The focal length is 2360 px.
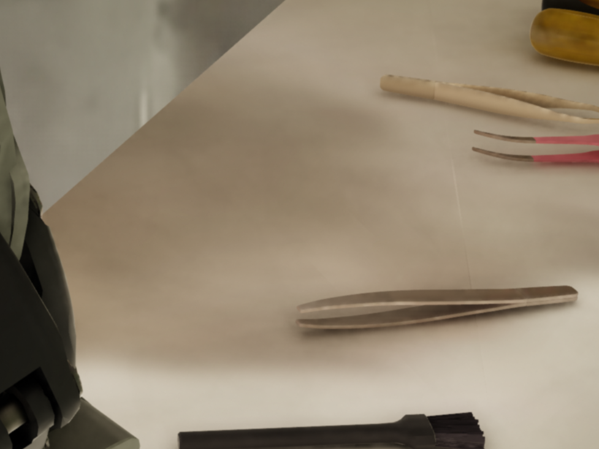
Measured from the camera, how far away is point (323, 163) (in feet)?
2.586

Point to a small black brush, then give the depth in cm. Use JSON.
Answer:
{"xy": [465, 435], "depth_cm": 59.6}

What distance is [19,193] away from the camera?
1.074 feet

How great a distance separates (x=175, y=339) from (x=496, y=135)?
7.23 inches

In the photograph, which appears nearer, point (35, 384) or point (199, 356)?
point (35, 384)

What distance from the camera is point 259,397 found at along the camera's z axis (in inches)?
24.51

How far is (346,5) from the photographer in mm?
960

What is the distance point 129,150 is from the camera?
0.792 meters

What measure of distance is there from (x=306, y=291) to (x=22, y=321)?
0.367 metres

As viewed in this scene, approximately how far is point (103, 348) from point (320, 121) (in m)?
0.203

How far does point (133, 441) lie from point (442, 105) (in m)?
0.492

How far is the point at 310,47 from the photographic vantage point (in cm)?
90.6

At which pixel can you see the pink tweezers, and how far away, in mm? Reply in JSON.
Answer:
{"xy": [580, 157], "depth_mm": 799}

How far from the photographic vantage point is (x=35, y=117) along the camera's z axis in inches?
50.20

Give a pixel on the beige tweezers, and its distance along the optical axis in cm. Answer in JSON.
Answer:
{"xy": [476, 94], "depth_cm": 84.4}

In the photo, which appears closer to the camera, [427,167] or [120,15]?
[427,167]

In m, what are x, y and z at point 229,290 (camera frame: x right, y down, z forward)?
(-0.020, 0.019, 0.687)

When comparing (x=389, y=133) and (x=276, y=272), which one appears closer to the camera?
(x=276, y=272)

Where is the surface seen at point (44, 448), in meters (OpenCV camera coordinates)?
(-0.038, 0.033, 0.352)

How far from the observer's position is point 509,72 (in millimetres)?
888
